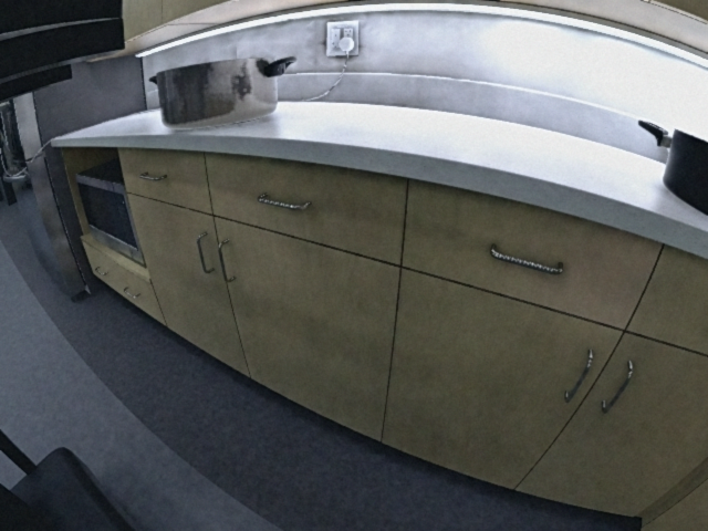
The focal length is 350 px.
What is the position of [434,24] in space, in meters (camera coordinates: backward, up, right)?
(-0.824, 0.683, 0.228)

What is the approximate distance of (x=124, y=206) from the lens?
102.8 cm

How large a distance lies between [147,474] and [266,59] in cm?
117.9

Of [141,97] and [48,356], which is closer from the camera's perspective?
[48,356]

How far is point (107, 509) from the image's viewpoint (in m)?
0.535

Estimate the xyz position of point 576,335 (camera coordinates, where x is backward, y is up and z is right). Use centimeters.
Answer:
(-46.4, -10.9, 34.5)

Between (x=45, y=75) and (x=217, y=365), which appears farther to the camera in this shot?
(x=217, y=365)

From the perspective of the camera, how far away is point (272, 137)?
0.543 metres

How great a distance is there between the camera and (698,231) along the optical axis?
0.286 m

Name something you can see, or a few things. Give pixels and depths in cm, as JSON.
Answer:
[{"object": "black pot", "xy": [689, 175], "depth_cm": 34.1}, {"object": "cabinet door", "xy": [321, 357], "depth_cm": 79.6}]

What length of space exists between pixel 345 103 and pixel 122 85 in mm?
1279

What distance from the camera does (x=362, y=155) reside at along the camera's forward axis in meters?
0.481

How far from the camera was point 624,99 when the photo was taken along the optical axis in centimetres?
66.4

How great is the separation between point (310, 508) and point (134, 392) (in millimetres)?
775

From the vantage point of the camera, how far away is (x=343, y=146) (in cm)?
48.9

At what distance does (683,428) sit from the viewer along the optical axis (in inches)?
16.05

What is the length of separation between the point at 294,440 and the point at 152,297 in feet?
2.417

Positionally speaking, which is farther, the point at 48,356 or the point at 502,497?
the point at 48,356
